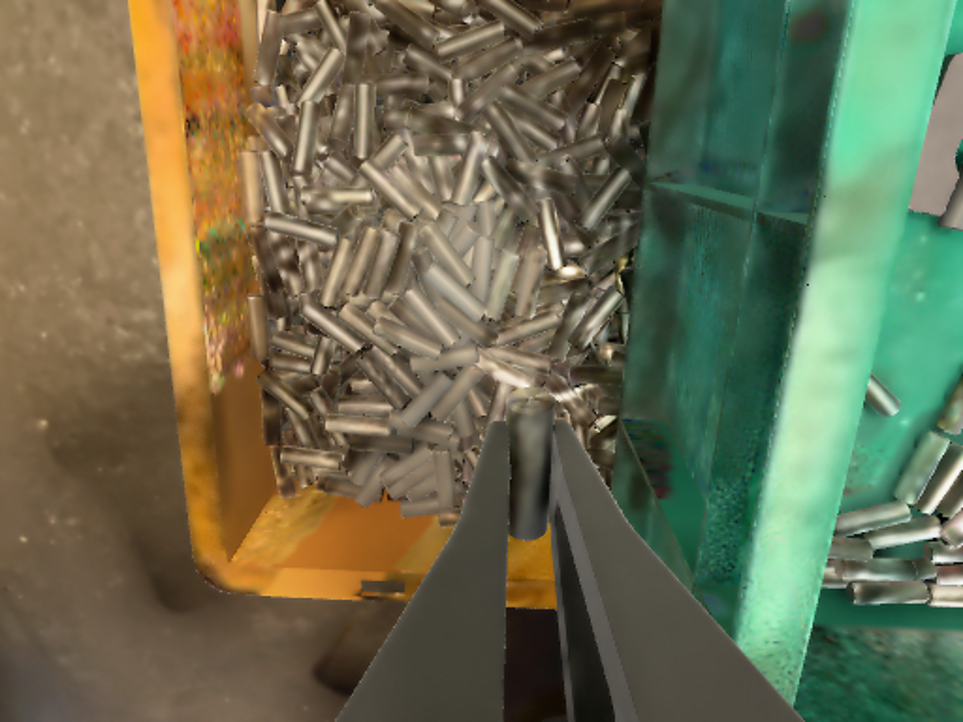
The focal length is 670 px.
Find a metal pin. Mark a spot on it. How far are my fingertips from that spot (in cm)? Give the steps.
Where the fingertips would meet: pixel (527, 439), depth ≈ 13.6 cm
Metal pin: pixel (518, 204), depth ≈ 29.8 cm
Forward = object depth - fingertip depth = 29.8 - 13.6 = 16.2 cm
Right of the fingertips ≈ 0.7 cm
Down from the fingertips ≈ -8.7 cm
Distance = √(forward² + right² + down²) = √(16.2² + 0.7² + (-8.7)²) = 18.4 cm
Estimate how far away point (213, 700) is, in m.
0.579
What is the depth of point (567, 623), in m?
0.119
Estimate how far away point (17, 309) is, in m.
0.472
